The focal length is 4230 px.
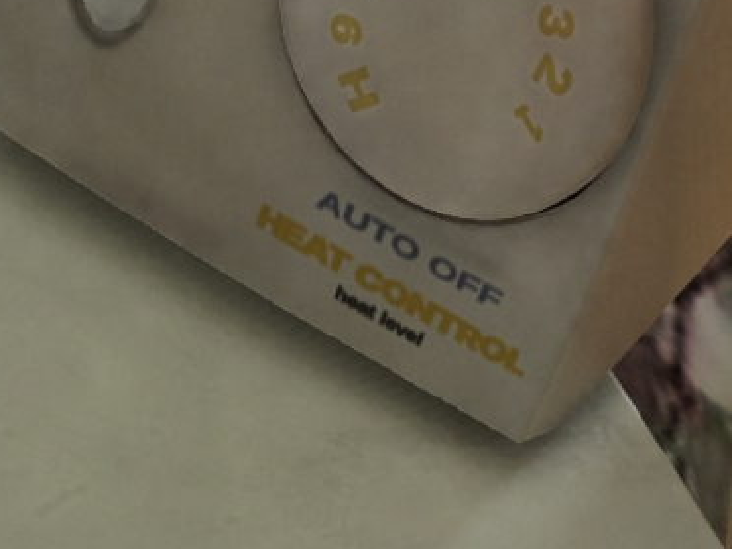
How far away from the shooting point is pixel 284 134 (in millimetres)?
597

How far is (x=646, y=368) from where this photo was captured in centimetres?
84.8

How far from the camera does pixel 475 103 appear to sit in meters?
0.576

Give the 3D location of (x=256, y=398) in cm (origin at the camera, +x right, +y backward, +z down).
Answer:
(-1.6, -61.1, 1.8)

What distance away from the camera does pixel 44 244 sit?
2.055 ft

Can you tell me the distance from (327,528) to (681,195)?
0.225ft

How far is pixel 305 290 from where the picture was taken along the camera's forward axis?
0.604 m

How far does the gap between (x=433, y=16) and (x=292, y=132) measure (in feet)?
0.107

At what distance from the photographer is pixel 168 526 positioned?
59.9cm

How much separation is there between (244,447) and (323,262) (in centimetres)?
2.9

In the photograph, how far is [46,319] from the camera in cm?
61.9

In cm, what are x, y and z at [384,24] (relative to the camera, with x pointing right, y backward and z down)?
(0.3, -58.0, -3.4)

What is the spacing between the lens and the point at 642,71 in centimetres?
56.9

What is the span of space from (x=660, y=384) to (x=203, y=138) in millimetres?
260

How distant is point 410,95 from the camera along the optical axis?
1.907 ft

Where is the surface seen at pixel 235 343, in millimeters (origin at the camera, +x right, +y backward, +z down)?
(-19, -616, 10)
